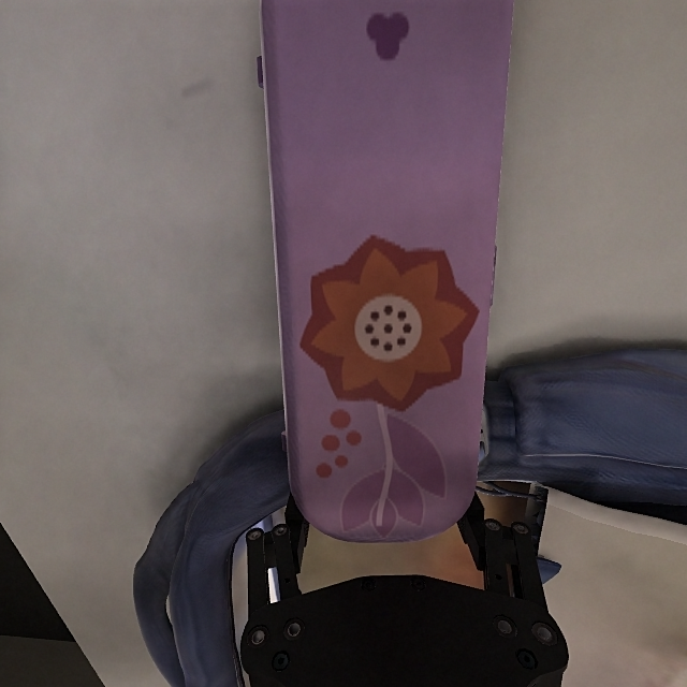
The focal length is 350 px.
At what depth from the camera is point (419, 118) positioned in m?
0.110

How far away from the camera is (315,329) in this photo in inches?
4.94

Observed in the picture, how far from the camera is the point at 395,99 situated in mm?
109

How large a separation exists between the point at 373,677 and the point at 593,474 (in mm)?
146

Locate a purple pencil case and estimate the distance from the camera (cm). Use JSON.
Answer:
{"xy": [389, 202], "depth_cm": 11.6}

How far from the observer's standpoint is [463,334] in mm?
126

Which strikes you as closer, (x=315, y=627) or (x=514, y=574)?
(x=315, y=627)

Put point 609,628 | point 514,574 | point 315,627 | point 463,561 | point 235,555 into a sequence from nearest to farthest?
point 315,627 → point 514,574 → point 609,628 → point 235,555 → point 463,561

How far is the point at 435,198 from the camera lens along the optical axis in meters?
0.115

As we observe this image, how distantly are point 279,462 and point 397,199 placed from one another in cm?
13.9

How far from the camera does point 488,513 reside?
0.240 metres

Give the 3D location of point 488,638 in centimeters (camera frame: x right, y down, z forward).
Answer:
(4.0, 8.1, 9.6)

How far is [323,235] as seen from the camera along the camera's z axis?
118 mm

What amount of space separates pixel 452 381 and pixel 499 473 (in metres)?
0.086

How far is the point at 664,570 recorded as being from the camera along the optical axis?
152mm

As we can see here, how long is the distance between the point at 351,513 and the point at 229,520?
0.233 ft

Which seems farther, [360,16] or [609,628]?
[609,628]

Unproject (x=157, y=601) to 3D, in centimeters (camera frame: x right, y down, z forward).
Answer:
(-11.3, 15.7, 21.2)
